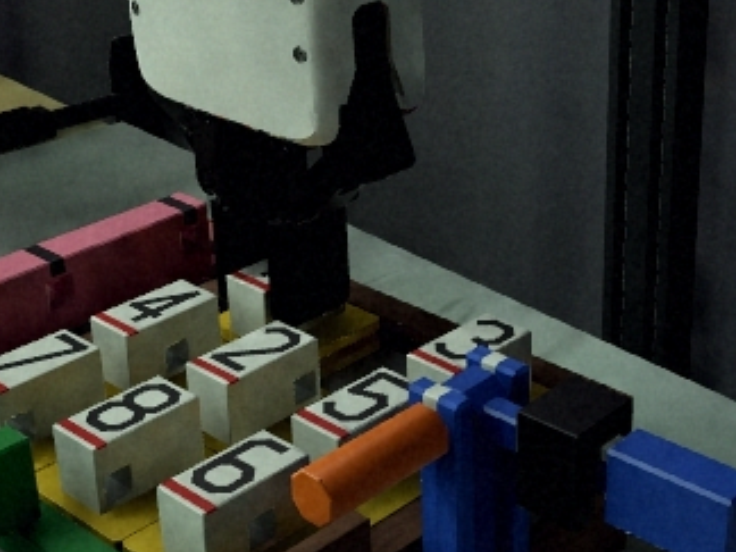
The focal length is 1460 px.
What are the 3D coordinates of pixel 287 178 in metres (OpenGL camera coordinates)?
(-0.026, 0.032, -0.478)

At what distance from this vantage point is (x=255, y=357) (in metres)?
0.461

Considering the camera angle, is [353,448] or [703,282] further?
[703,282]

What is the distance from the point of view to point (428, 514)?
1.322ft

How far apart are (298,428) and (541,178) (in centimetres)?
34.6

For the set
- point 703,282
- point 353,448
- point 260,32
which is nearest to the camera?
point 353,448

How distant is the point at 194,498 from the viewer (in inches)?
15.52

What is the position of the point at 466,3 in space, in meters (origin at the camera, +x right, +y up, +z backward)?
(0.051, 0.140, -0.747)

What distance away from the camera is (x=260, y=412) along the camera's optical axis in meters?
0.462

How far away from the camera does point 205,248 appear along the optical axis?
58.6cm

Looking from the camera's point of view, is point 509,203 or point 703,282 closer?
point 703,282

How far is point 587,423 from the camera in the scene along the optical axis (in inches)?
14.20

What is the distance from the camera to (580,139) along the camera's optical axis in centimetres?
71.3

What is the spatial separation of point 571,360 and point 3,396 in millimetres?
313

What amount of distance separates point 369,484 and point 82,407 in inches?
5.57

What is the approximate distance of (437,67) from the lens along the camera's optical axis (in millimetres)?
781

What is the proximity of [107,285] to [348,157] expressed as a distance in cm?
13.6
